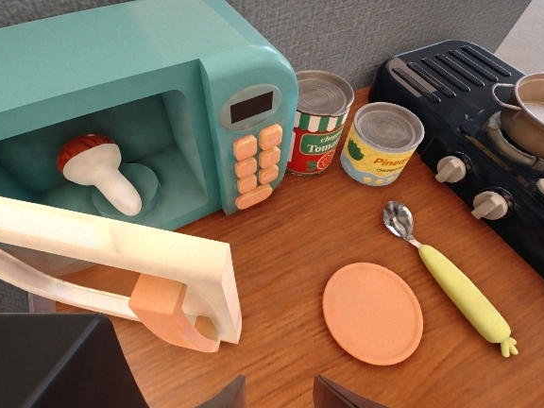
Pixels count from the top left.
how far is it the small spoon @ <500, 332> to the orange plate @ <355, 321>
No need to be exact. Use a full sentence.
The actual distance between the small spoon @ <500, 332> and the orange plate @ <355, 321> is close to 4 inches.
how far is it the spot at <441, 240> to the spot at <338, 174>
No need to be exact. Use a full sentence.
The actual distance between the spot at <441, 240> and the spot at <338, 174> is close to 5 inches.
how far is it the spot at <0, 4> to the spot at <251, 53>
No need to be exact. Use a full sentence.
The actual distance between the spot at <0, 4> and the spot at <251, 53> is close to 6 inches.
how far is it the spot at <28, 93> to the spot at <488, 379>
No need to be exact. Use a full sentence.
The actual distance between the spot at <28, 93> and the spot at <488, 379> is close to 14 inches.
Say which is nearer to the lens: the spot at <28, 93> or the orange plate @ <355, 321>. Use a full sentence.
Measured from the camera, the closer of the spot at <28, 93> and the orange plate @ <355, 321> is the spot at <28, 93>.
please estimate depth for the small spoon @ <500, 332>
No need to be exact. Use a full sentence.
From the viewpoint of this photo, the small spoon @ <500, 332> is 9 inches away.
